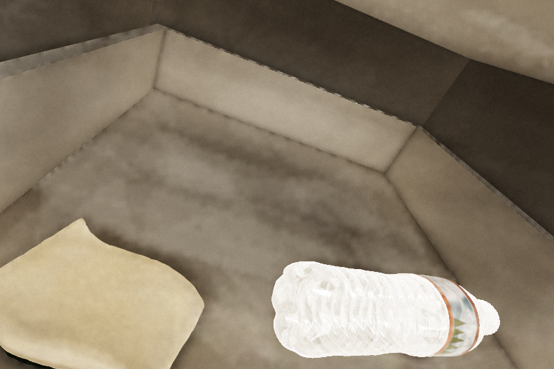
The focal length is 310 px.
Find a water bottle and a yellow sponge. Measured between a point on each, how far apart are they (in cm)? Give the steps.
Water bottle: pixel (436, 325), depth ≈ 22.1 cm
Yellow sponge: pixel (51, 288), depth ≈ 17.0 cm
Gap across the image ≈ 25.1 cm
Depth gap = 22.1 - 17.0 = 5.1 cm
Distance = √(gap across the image² + depth gap²) = √(25.1² + 5.1²) = 25.6 cm
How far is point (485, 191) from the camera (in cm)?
38.1
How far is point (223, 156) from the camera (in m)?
0.43
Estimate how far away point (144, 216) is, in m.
0.28
